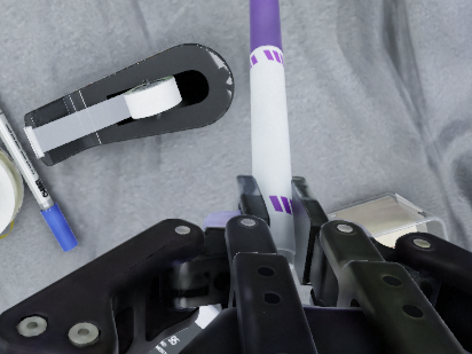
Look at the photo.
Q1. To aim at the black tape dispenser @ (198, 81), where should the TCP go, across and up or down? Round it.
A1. Shift it 3 centimeters to the left and 1 centimeter up.

